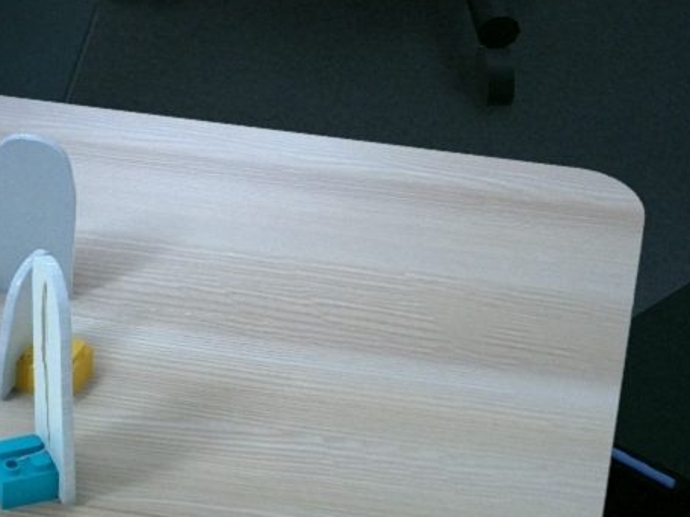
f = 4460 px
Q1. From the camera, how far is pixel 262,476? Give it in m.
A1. 2.41 m

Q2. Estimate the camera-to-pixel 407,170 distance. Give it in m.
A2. 2.65 m

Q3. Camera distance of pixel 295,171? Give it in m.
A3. 2.64 m

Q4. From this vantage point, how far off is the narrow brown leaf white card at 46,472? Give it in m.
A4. 2.38 m

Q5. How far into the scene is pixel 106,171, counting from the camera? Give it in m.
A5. 2.63 m

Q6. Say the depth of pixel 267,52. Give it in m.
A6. 4.06 m

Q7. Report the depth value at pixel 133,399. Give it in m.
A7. 2.46 m

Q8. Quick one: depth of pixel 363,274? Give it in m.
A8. 2.56 m

